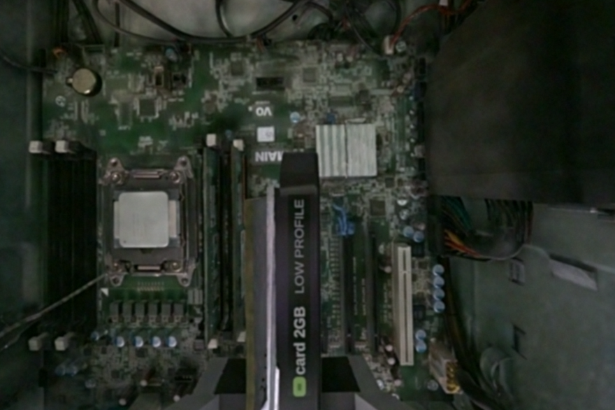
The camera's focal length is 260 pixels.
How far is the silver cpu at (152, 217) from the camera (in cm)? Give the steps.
Real size ≈ 5.1 cm
Endpoints: (113, 219), (180, 217)
Size in the image = √((180 − 113)² + (219 − 217)²) = 67 px
Distance = focal length × real size ÷ size in the image = 260 × 5.1 ÷ 67 = 19.8 cm
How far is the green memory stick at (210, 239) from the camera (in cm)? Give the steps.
Real size ≈ 13.3 cm
Endpoints: (210, 149), (212, 337)
Size in the image = √((212 − 210)² + (337 − 149)²) = 188 px
Distance = focal length × real size ÷ size in the image = 260 × 13.3 ÷ 188 = 18.4 cm
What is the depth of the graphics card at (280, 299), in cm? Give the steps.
Real size ≈ 1.6 cm
Endpoints: (245, 299), (320, 299)
Size in the image = 320 − 245 = 75 px
Distance = focal length × real size ÷ size in the image = 260 × 1.6 ÷ 75 = 5.5 cm
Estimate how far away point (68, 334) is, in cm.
20.0
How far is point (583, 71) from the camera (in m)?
0.086
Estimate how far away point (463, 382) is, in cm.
15.7
